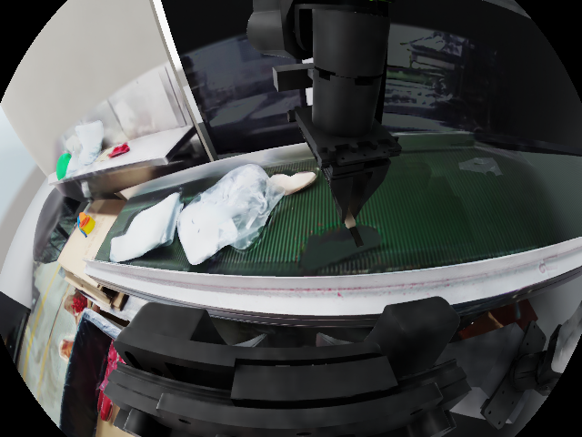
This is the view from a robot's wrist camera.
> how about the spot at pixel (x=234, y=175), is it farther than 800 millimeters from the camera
nope
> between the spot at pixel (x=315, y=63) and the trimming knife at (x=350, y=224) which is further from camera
the trimming knife at (x=350, y=224)
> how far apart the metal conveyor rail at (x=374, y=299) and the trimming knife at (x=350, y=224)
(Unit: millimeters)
approx. 109 millimeters
